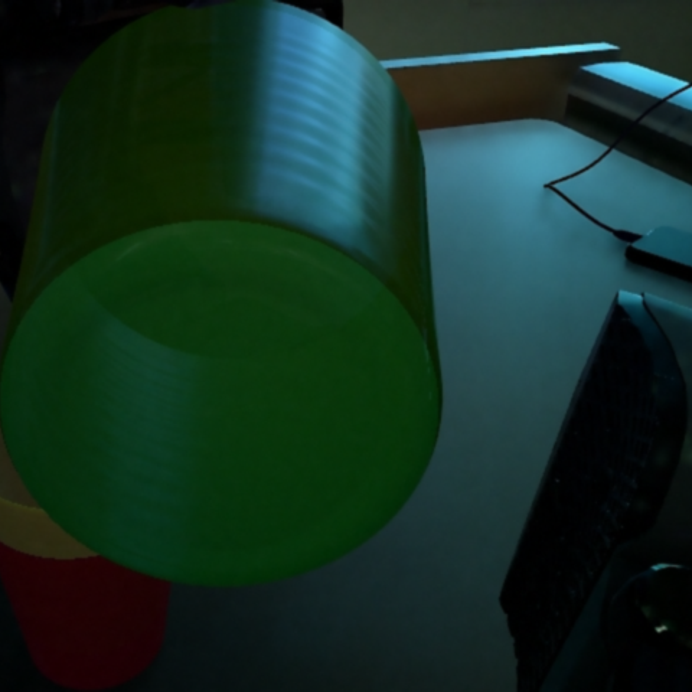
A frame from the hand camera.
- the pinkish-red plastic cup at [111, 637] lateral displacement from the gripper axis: left by 5.0 cm
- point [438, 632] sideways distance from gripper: right by 8.2 cm
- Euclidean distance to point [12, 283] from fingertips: 10.2 cm
